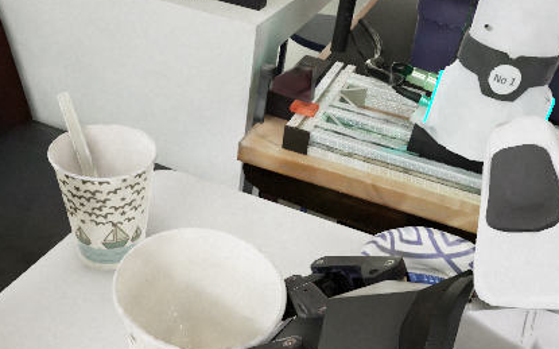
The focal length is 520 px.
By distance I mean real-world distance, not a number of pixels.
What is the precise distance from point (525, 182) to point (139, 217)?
0.363 metres

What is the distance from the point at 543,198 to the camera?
6.09 inches

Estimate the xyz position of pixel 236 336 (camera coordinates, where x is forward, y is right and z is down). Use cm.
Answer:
(32.5, -2.7, 10.2)

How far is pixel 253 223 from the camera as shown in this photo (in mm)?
565

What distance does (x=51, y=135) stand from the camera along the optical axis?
110.4cm

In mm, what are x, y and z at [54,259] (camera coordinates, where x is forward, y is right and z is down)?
(485, -211, 80)

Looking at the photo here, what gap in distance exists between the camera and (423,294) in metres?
0.177

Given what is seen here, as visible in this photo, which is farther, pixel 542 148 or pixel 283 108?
pixel 283 108

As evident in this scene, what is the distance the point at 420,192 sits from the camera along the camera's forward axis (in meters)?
0.694

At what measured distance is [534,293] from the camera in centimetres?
13.9

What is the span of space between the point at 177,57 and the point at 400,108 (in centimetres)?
40.5

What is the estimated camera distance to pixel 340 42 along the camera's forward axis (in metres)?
1.050

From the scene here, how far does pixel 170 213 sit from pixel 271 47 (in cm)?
49.5

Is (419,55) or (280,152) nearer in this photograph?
(280,152)

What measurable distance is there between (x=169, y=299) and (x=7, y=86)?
0.939m

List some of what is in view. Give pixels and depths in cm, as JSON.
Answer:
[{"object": "thick black cord", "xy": [403, 70], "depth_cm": 78.5}, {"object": "cream plastic knife", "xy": [85, 161], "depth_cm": 46.8}, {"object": "paper cup", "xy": [124, 193], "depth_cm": 42.7}]

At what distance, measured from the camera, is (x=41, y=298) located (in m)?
0.446
